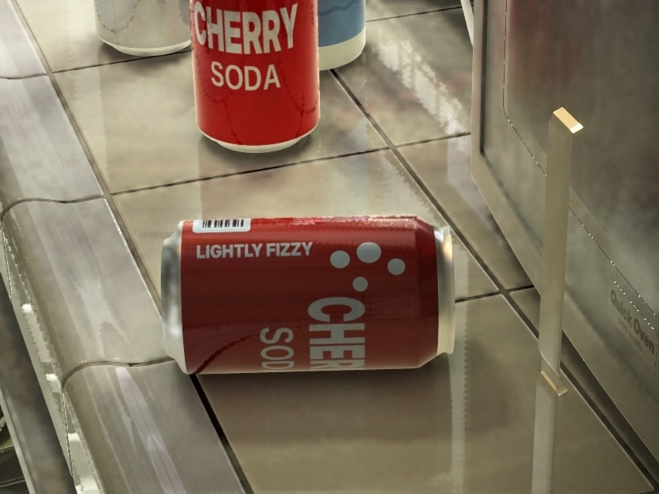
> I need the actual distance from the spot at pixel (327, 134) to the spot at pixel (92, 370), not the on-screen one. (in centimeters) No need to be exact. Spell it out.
Twenty-five centimetres.
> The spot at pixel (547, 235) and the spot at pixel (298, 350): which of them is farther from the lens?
The spot at pixel (298, 350).
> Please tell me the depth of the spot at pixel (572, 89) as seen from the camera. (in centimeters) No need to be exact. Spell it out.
Seventy-six centimetres.
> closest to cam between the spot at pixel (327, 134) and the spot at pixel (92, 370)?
The spot at pixel (92, 370).
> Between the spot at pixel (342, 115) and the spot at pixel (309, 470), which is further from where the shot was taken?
The spot at pixel (342, 115).
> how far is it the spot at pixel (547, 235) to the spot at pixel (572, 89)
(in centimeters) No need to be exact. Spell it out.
Fifty centimetres.
